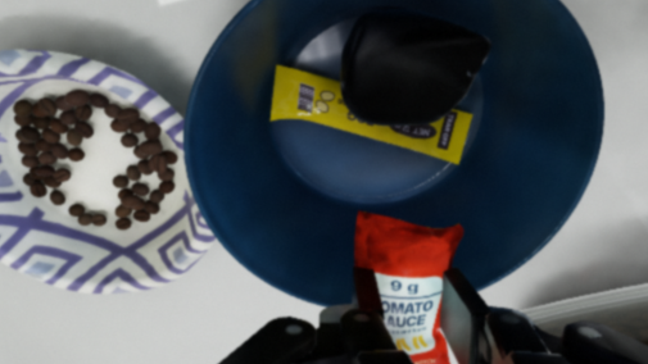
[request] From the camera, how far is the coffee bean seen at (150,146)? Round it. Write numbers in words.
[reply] twenty-four centimetres
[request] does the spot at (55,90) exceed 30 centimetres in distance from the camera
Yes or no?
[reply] no
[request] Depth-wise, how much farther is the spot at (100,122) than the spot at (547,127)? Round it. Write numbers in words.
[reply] four centimetres
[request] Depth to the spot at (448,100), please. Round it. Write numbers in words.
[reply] eighteen centimetres
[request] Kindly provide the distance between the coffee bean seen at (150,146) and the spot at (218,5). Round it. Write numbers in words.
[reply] eight centimetres
